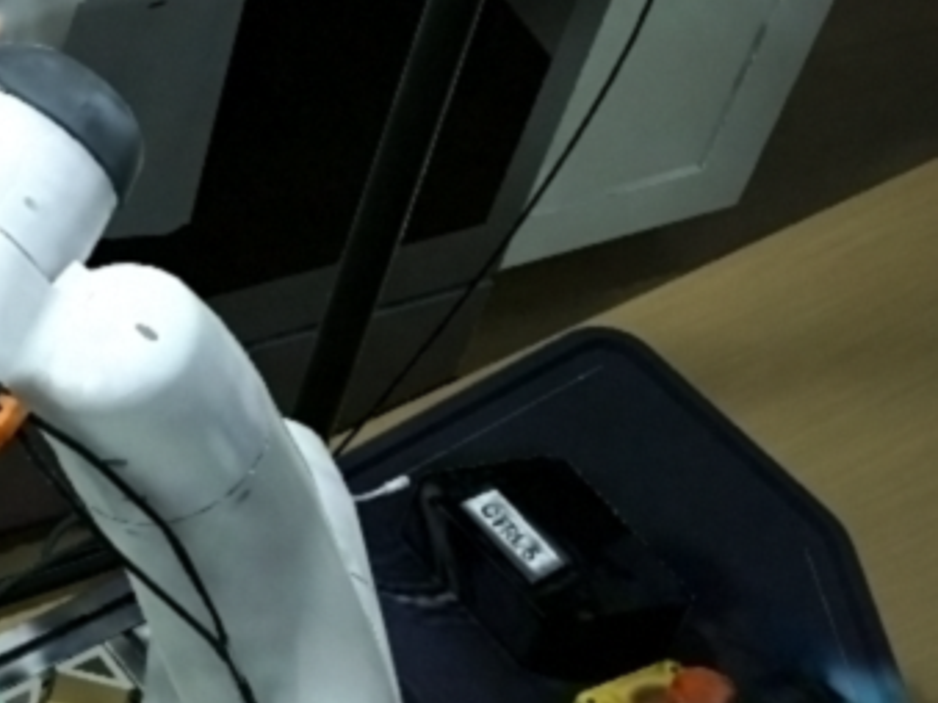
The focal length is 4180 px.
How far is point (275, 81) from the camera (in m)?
3.364
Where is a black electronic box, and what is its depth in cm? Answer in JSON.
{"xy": [518, 588], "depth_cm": 249.0}
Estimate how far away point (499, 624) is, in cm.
251.7
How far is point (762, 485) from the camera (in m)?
2.648
